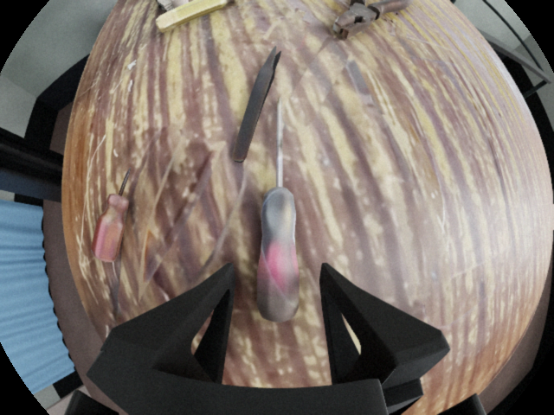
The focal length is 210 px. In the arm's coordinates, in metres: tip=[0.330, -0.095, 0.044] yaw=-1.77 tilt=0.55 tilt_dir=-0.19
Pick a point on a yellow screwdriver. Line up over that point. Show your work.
Yellow screwdriver: pixel (183, 17)
Going straight down, the gripper lands at: (277, 268)
Gap right in the picture ≈ -0.098 m
Gap up in the picture ≈ 0.240 m
Picture right, in the arm's axes = (cos(yaw), sin(yaw)) = (cos(-1.77), sin(-1.77)) = (-0.198, -0.980)
Picture up, in the arm's axes = (-sin(yaw), cos(yaw)) = (0.980, -0.198)
Move = gap right × picture right + gap up × picture up = -0.098 × (-0.198, -0.980) + 0.240 × (0.980, -0.198) = (0.255, 0.049) m
Target = tip + move = (0.330, -0.095) + (0.255, 0.049) = (0.585, -0.046) m
Distance to move = √(0.255² + 0.049²) = 0.260 m
Lined up before the move (within 0.02 m)? 0.260 ≥ 0.02, so no
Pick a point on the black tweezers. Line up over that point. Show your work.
Black tweezers: pixel (265, 83)
Going straight down, the gripper lands at: (277, 268)
Gap right in the picture ≈ -0.008 m
Gap up in the picture ≈ 0.128 m
Picture right, in the arm's axes = (cos(yaw), sin(yaw)) = (cos(-1.77), sin(-1.77)) = (-0.198, -0.980)
Picture up, in the arm's axes = (-sin(yaw), cos(yaw)) = (0.980, -0.198)
Move = gap right × picture right + gap up × picture up = -0.008 × (-0.198, -0.980) + 0.128 × (0.980, -0.198) = (0.127, -0.018) m
Target = tip + move = (0.330, -0.095) + (0.127, -0.018) = (0.457, -0.113) m
Distance to move = √(0.127² + (-0.018)²) = 0.128 m
Lined up before the move (within 0.02 m)? 0.128 ≥ 0.02, so no
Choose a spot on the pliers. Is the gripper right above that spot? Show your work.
Pliers: pixel (373, 11)
Going straight down, the gripper lands at: (277, 268)
Gap right in the picture ≈ 0.104 m
Gap up in the picture ≈ 0.247 m
Picture right, in the arm's axes = (cos(yaw), sin(yaw)) = (cos(-1.77), sin(-1.77)) = (-0.198, -0.980)
Picture up, in the arm's axes = (-sin(yaw), cos(yaw)) = (0.980, -0.198)
Move = gap right × picture right + gap up × picture up = 0.104 × (-0.198, -0.980) + 0.247 × (0.980, -0.198) = (0.221, -0.151) m
Target = tip + move = (0.330, -0.095) + (0.221, -0.151) = (0.551, -0.246) m
Distance to move = √(0.221² + (-0.151)²) = 0.268 m
Lined up (within 0.02 m)? 0.268 ≥ 0.02, so no
